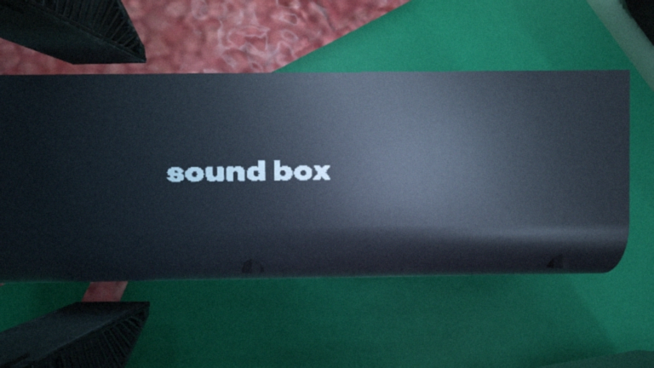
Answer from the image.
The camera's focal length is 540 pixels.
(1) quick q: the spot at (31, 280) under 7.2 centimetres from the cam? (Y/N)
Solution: N
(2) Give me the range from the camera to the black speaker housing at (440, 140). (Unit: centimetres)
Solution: Around 15.3 centimetres
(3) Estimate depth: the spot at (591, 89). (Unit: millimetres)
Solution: Around 154 millimetres
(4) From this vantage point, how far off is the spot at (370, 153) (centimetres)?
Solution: Around 15.3 centimetres
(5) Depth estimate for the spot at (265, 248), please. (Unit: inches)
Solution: Around 6.1 inches
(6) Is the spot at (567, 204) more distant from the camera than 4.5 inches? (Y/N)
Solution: Y
